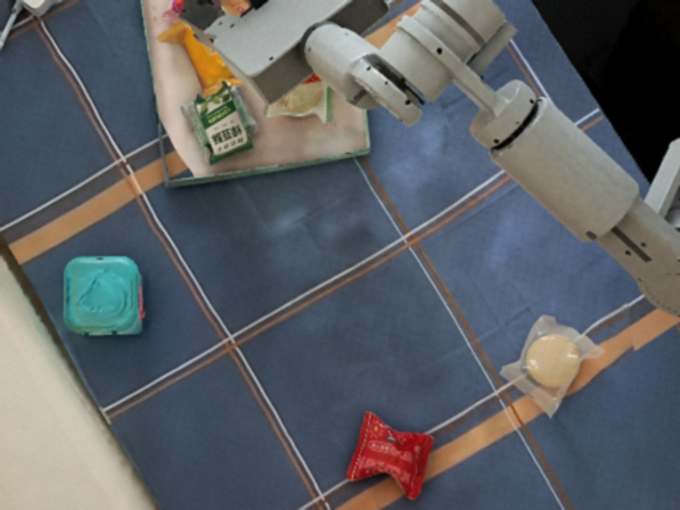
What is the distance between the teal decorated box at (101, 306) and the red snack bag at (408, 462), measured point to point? 0.37 metres
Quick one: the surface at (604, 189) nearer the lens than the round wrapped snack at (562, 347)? yes
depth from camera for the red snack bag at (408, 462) 1.83 metres
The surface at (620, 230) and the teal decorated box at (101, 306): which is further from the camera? the teal decorated box at (101, 306)
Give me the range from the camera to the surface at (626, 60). 2.28 metres
